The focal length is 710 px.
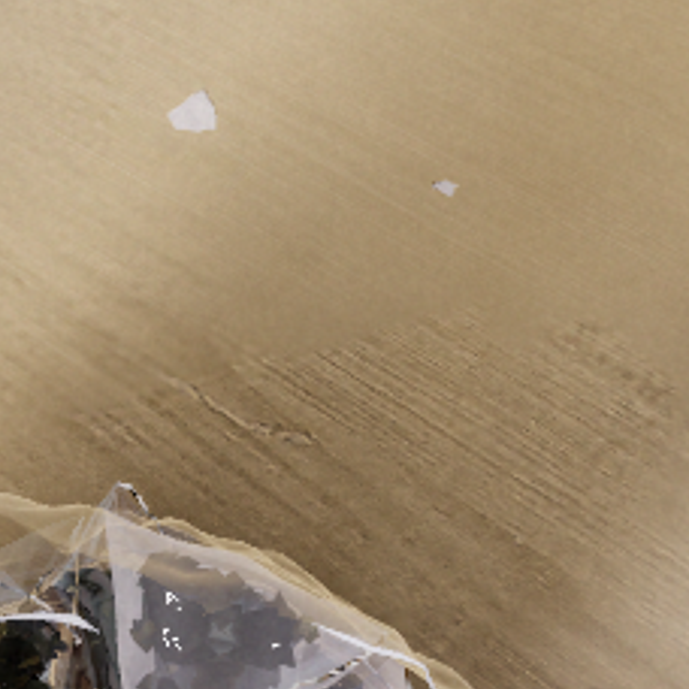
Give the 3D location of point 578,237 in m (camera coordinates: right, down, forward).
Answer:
(0.062, -0.028, 0.220)

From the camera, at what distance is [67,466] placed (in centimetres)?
18.4

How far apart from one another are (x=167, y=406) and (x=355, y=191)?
0.083 metres

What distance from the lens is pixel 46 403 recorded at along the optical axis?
0.621 feet

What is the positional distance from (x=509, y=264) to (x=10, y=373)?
14.4 centimetres

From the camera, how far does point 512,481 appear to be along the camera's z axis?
7.73 inches

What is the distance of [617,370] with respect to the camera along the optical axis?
0.209m

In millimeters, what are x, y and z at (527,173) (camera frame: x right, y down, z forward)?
(49, -47, 225)

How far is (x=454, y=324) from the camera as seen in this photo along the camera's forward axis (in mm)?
209

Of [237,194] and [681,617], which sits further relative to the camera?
[237,194]

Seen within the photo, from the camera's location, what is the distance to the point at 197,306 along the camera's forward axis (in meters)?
0.203

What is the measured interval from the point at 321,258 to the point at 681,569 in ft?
0.403

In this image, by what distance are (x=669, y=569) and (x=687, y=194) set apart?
10.4cm

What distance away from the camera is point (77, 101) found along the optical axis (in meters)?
0.220

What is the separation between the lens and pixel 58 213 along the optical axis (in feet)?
0.682

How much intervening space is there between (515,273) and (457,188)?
3.0 cm

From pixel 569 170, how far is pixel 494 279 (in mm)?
40

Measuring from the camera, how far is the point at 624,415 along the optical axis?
20.5cm

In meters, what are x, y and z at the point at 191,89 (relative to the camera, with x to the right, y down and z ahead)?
(-0.049, -0.078, 0.225)
